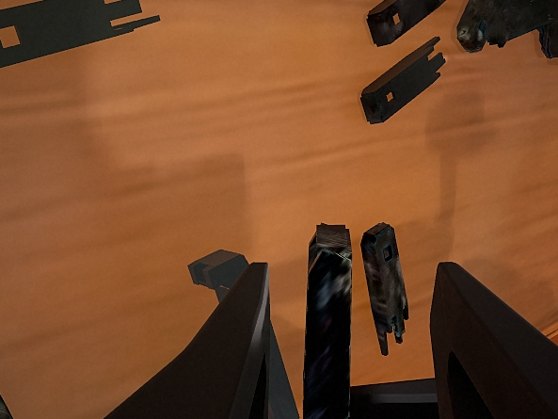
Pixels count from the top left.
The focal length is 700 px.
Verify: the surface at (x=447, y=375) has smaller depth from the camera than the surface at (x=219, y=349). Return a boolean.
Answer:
false
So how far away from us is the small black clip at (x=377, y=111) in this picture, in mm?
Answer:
approximately 267 mm
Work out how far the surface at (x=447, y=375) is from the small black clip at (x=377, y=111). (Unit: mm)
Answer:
approximately 173 mm
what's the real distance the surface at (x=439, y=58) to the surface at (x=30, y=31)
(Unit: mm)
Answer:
approximately 173 mm
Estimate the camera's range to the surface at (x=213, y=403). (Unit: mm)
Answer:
approximately 69 mm
